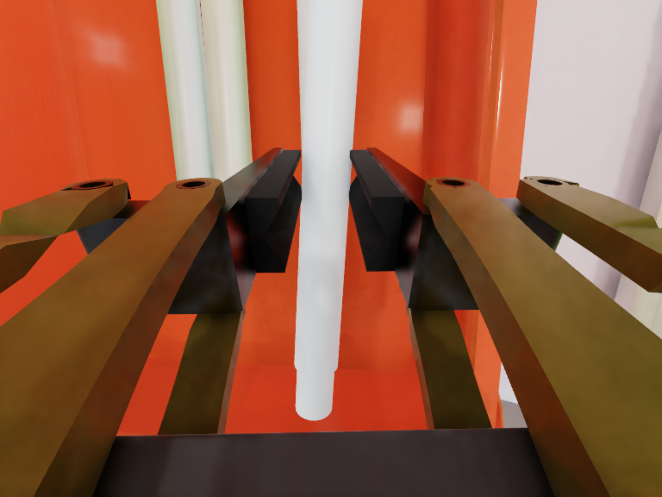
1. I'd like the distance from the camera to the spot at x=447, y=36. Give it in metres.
Estimated at 0.149 metres.
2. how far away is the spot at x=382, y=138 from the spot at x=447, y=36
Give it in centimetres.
It's about 6.1 centimetres.
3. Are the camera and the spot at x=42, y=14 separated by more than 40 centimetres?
No.
